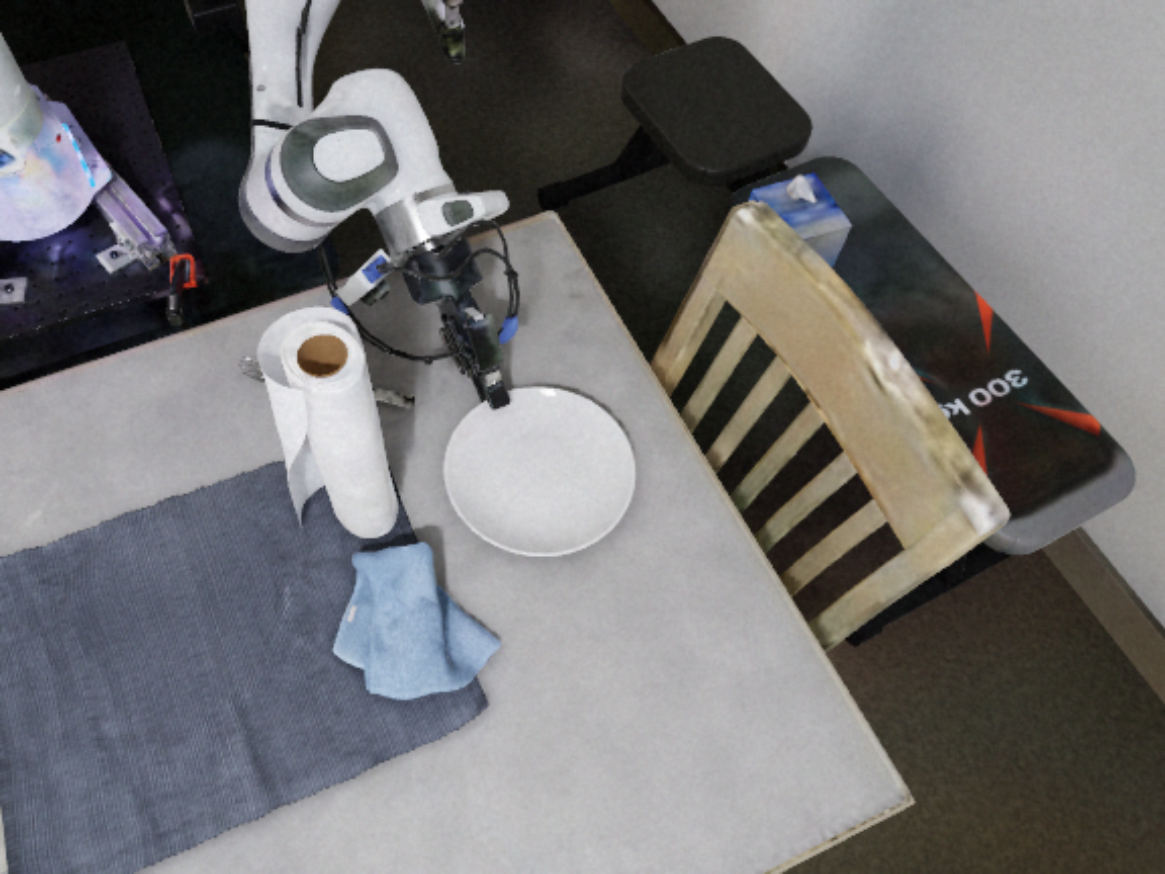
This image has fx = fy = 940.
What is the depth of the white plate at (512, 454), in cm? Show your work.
Physical size ≈ 19.7 cm
Edge pixels: (442, 471), (635, 471)
Apparent size = 635 - 442 = 193 px
Distance from the camera = focal length · physical size / apparent size = 940 · 19.7 / 193 = 95.9 cm
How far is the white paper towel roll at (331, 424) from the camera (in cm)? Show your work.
Physical size ≈ 8.2 cm
Edge pixels: (281, 437), (378, 413)
Apparent size = √((378 - 281)² + (437 - 413)²) = 100 px
Distance from the camera = focal length · physical size / apparent size = 940 · 8.2 / 100 = 77.1 cm
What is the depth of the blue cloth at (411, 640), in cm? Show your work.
Physical size ≈ 15.7 cm
Edge pixels: (351, 558), (449, 691)
Apparent size = √((449 - 351)² + (691 - 558)²) = 165 px
Distance from the camera = focal length · physical size / apparent size = 940 · 15.7 / 165 = 89.4 cm
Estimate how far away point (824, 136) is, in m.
1.952
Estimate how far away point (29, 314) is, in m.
1.097
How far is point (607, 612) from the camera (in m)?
0.920
